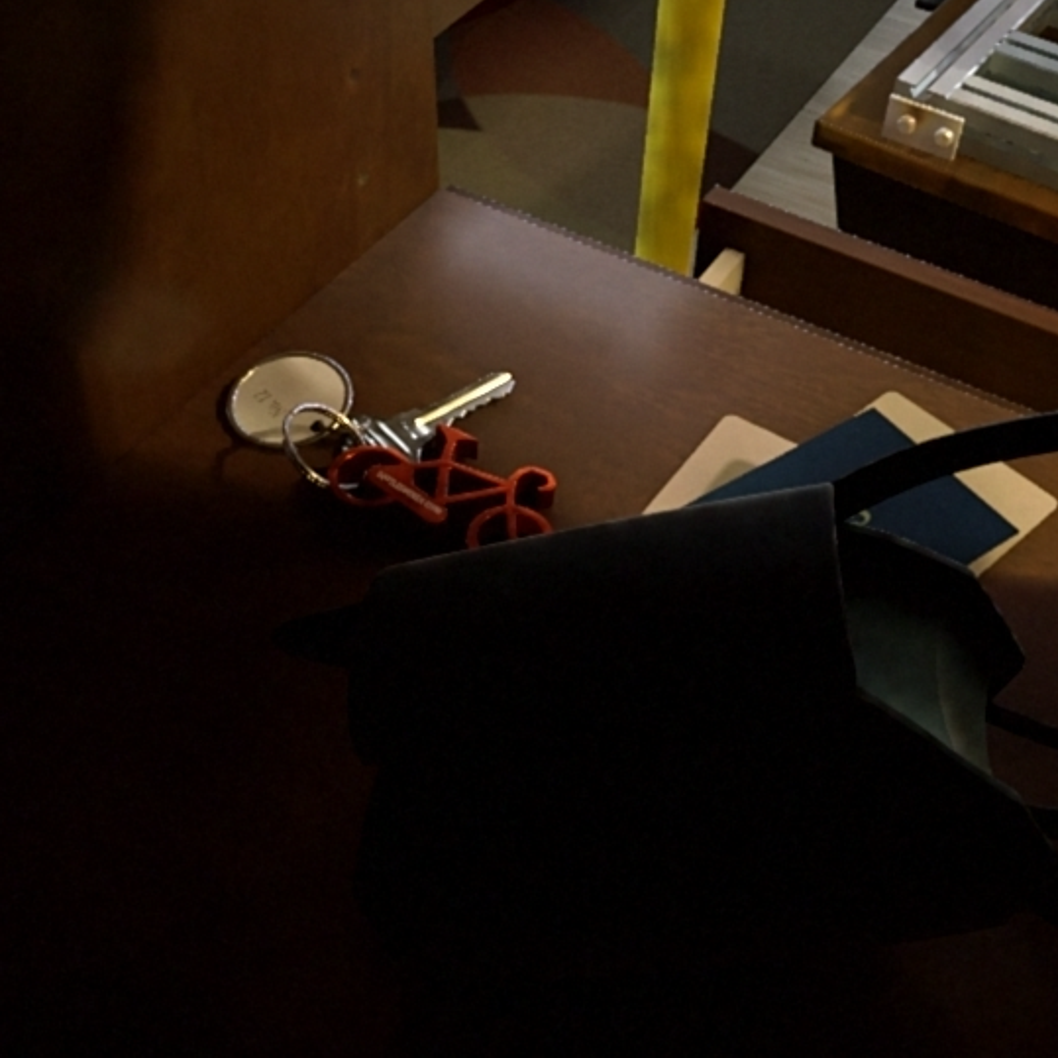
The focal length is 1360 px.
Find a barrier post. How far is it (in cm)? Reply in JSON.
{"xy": [693, 50], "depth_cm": 130.9}
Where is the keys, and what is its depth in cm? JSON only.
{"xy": [383, 450], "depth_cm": 32.4}
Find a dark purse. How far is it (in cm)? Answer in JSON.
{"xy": [723, 640], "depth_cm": 16.6}
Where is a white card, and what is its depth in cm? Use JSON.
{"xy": [1037, 505], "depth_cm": 33.3}
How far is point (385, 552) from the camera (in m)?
0.314
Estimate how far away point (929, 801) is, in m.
0.179
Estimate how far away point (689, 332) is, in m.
0.375
